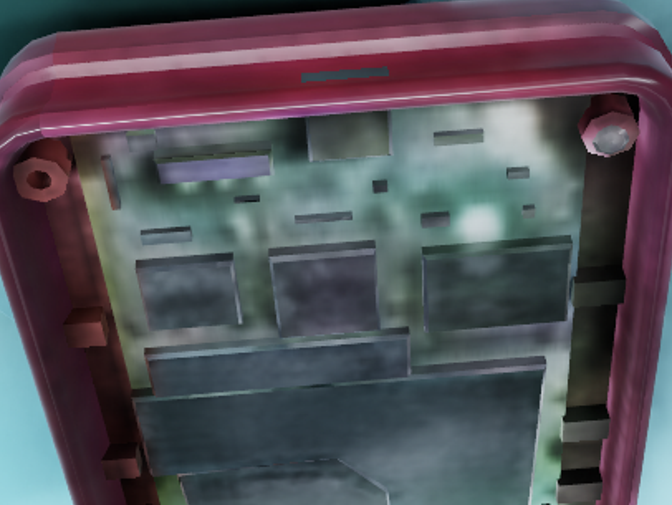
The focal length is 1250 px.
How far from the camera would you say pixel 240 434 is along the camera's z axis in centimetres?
12.3

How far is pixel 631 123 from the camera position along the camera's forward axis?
0.101 metres

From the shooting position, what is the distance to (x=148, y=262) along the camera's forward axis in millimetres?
109

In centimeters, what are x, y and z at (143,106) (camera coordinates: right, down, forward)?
(-1.5, -1.1, 9.5)

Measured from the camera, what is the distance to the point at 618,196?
109 millimetres

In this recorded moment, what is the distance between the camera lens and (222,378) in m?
0.118

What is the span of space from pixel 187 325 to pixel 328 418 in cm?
1.8

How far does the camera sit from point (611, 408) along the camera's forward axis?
0.411 feet

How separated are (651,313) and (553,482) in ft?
0.094

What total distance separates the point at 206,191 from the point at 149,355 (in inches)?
0.75

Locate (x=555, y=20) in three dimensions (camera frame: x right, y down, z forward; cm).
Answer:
(1.8, -1.9, 10.0)

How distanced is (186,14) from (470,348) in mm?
41

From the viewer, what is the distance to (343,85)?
0.096 metres

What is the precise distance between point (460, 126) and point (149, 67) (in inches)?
1.01

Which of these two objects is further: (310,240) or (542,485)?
(542,485)

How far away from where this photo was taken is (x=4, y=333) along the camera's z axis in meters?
0.129

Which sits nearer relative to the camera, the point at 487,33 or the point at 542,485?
the point at 487,33

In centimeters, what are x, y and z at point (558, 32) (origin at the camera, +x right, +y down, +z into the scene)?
(1.8, -1.8, 10.1)

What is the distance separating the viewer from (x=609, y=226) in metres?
0.111

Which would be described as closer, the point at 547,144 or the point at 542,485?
the point at 547,144

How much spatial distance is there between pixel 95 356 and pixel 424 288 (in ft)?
0.105
